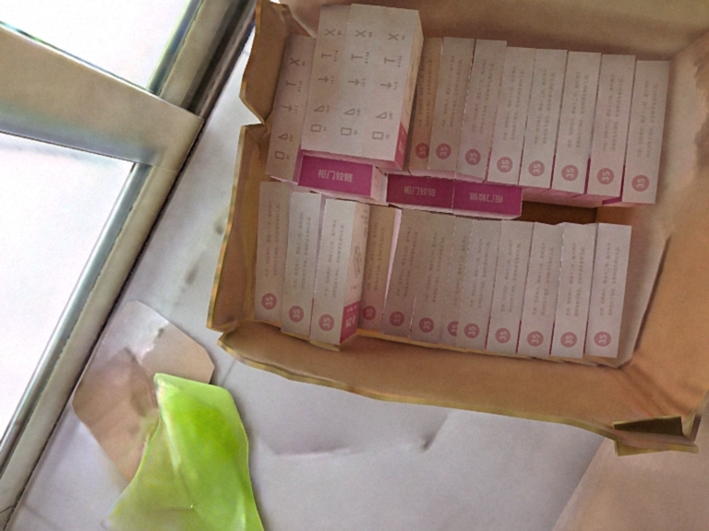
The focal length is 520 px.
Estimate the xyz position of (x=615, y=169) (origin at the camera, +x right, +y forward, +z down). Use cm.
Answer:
(23.1, 45.7, -8.5)

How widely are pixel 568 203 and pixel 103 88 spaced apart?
53.5 cm

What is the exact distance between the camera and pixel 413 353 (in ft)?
1.542

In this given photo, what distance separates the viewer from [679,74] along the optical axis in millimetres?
433

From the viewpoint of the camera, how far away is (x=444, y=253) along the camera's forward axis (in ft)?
1.614

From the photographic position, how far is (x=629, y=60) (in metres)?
0.450

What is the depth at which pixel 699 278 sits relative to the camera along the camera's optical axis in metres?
0.380

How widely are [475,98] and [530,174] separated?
86 millimetres

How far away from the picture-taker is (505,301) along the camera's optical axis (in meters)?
0.482

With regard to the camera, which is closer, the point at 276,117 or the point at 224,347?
the point at 224,347

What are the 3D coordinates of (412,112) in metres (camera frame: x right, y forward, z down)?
(0.055, 0.490, -0.146)

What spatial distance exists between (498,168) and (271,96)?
214mm

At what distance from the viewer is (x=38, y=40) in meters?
0.501

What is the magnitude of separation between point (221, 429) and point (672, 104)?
0.663 meters

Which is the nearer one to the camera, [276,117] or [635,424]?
[635,424]

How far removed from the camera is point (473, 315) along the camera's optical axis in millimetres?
491

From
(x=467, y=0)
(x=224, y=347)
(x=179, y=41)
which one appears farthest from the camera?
(x=179, y=41)

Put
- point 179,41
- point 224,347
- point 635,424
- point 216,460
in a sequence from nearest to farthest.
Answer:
point 635,424, point 224,347, point 179,41, point 216,460

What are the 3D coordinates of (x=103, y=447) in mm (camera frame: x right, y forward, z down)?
(-389, 802, 283)

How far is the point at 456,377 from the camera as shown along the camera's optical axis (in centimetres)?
41.4

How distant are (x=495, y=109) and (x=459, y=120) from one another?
33mm

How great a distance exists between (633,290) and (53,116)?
0.582 meters
